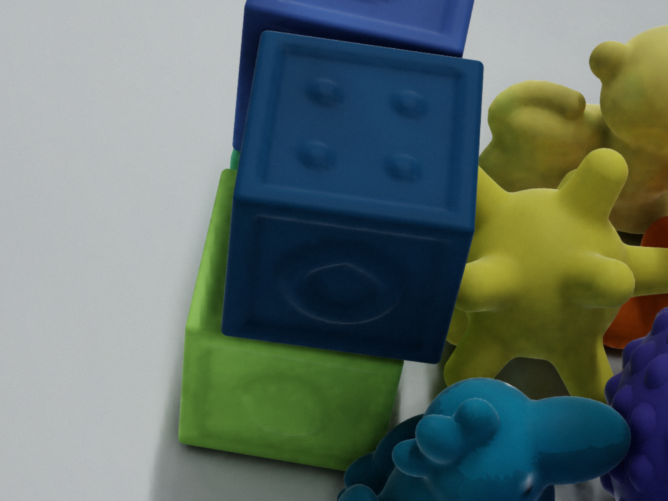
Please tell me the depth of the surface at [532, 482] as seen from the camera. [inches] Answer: 16.2 inches.
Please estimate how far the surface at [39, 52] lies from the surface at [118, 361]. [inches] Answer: 4.8 inches.
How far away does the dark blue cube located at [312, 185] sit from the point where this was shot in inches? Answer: 15.5 inches.
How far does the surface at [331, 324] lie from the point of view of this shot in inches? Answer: 16.7 inches.
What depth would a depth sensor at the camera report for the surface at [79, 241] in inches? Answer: 20.1 inches.
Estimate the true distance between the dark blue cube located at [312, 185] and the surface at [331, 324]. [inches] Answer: 1.7 inches.
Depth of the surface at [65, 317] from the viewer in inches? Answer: 19.4 inches.
